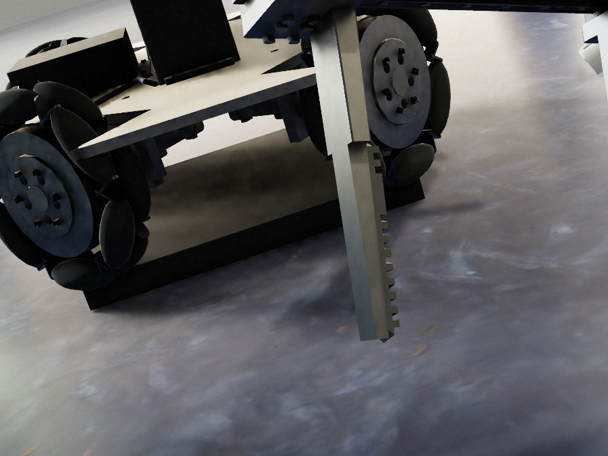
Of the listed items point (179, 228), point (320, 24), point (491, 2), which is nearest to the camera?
point (320, 24)

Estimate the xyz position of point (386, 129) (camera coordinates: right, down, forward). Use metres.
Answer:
(0.067, -0.080, 0.795)

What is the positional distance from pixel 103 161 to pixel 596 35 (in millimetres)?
472

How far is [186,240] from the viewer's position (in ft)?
2.769

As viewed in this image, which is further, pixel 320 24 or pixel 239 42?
pixel 239 42

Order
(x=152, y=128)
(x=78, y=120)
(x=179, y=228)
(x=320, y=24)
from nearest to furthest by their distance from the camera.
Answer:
1. (x=320, y=24)
2. (x=152, y=128)
3. (x=78, y=120)
4. (x=179, y=228)

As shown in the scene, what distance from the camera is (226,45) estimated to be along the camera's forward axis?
2.712ft

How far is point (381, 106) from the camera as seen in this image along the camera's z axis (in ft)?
2.577

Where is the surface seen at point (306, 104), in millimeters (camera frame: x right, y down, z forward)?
(2, -95, 758)

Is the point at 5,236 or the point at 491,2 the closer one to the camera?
the point at 491,2

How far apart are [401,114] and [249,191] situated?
185 mm

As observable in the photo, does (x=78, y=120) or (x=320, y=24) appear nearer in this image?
(x=320, y=24)

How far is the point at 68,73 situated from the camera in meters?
0.882

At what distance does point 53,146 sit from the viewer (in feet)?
2.480

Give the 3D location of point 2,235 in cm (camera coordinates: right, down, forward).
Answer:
(-25.3, 0.6, 83.9)

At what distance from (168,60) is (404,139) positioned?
0.681 feet

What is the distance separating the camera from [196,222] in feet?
2.899

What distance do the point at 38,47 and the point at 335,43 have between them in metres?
0.814

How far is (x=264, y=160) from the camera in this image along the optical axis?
1.008 meters

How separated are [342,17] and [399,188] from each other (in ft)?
1.843

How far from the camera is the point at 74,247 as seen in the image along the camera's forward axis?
0.798 m

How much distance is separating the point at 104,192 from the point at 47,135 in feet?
0.219

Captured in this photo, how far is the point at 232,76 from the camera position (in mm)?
774
